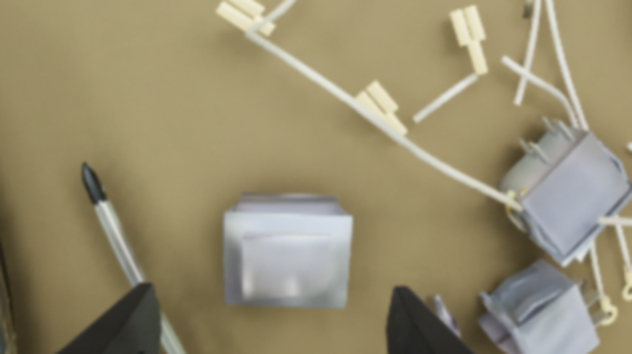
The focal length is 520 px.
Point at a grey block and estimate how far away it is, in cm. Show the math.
Position in the image: (309, 258)
Edge pixels: (222, 248), (350, 252)
Size in the image = √((350 - 222)² + (252 - 248)²) = 128 px
Physical size ≈ 3.0 cm
Depth = focal length × physical size / size in the image = 520 × 3.0 / 128 = 12.2 cm
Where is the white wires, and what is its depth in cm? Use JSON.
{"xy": [231, 13], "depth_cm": 11.8}
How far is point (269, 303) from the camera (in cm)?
12.4
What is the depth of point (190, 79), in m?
0.135
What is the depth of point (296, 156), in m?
0.139
